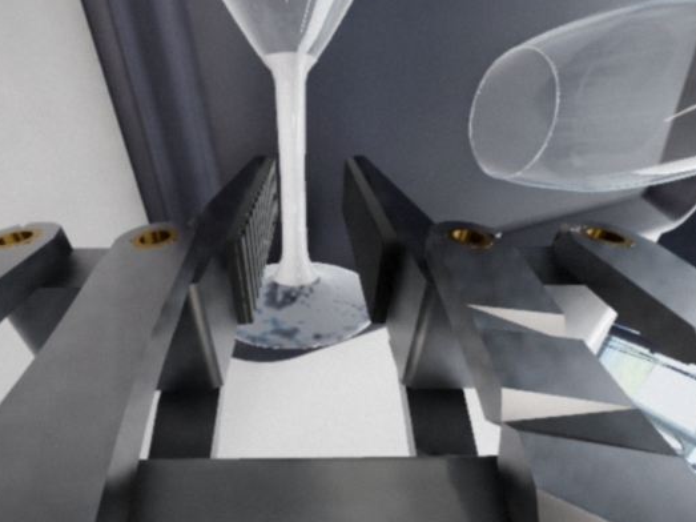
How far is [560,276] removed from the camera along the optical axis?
1.80 inches

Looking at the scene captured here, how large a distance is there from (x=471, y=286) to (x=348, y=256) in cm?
13.4

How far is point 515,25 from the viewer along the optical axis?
6.64 inches

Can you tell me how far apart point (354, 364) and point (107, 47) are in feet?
0.636

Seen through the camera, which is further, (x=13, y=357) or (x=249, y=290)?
(x=13, y=357)

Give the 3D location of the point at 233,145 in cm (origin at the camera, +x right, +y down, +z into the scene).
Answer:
(-5.0, -5.0, 12.0)

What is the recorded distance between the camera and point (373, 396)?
0.220m

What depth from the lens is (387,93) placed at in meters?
0.146

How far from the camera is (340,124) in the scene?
0.139m

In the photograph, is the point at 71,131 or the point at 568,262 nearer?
the point at 568,262

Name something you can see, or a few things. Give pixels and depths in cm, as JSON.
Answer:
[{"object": "clear wine glass", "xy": [583, 135], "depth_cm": 13.2}]

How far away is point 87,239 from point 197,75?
3.11 inches

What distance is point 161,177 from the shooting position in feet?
0.299

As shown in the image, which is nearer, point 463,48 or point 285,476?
point 285,476

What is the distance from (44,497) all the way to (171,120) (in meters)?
0.112

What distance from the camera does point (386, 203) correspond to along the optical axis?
67 mm

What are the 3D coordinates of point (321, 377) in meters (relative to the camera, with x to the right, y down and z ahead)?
(-0.020, 0.074, 0.191)

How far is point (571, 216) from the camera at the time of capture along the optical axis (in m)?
0.247
